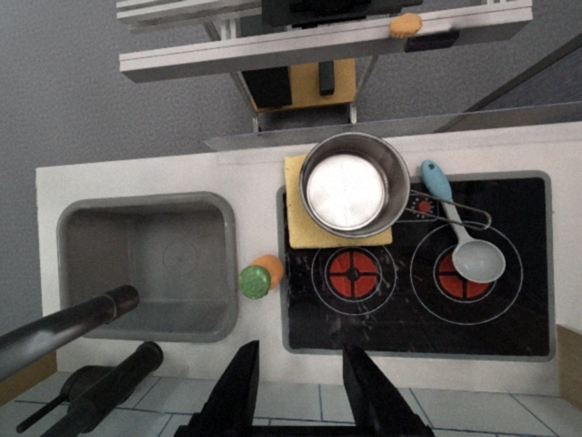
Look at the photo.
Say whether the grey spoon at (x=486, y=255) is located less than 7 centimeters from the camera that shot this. No.
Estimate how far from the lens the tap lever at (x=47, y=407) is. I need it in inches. 6.1 inches.
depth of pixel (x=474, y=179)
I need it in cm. 17.4 centimeters.
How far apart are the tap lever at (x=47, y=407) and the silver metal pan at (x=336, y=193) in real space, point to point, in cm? 34.0 centimeters.
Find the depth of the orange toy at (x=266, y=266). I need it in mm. 171 millimeters.
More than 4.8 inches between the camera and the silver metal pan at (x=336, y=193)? Yes.
